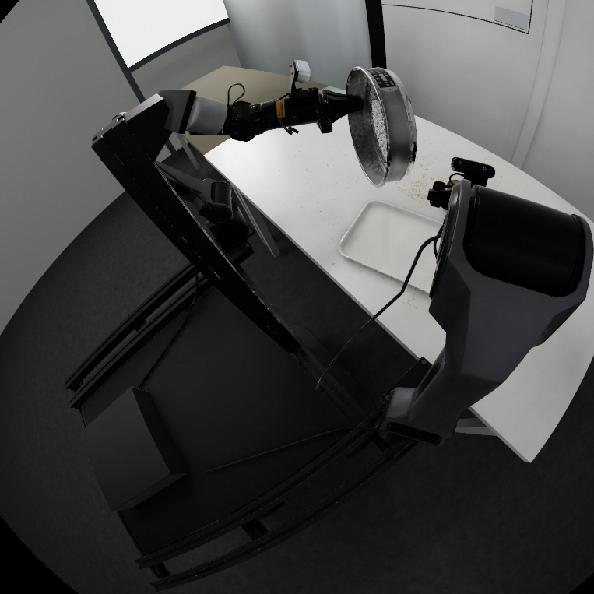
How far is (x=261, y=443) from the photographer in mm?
521

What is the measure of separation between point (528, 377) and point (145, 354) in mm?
910

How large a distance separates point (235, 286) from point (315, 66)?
1.982 meters

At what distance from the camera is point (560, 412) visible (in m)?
0.354

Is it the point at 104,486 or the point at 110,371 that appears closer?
the point at 104,486

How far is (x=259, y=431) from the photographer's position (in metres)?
0.532

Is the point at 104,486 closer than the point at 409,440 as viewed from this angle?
No

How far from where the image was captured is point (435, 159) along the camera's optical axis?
2.309 ft

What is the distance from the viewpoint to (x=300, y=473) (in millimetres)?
456

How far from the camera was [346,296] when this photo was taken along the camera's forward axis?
141.3cm

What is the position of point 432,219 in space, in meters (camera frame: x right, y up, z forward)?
(0.327, 0.183, 0.604)

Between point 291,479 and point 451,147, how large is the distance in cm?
100.3

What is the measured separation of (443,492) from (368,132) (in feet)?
4.423

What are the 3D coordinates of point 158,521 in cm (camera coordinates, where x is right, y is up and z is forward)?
(-35.0, -55.3, 47.7)

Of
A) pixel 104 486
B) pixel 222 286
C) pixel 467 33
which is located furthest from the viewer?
pixel 467 33

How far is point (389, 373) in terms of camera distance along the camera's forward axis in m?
1.196

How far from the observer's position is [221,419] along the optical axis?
0.562 meters
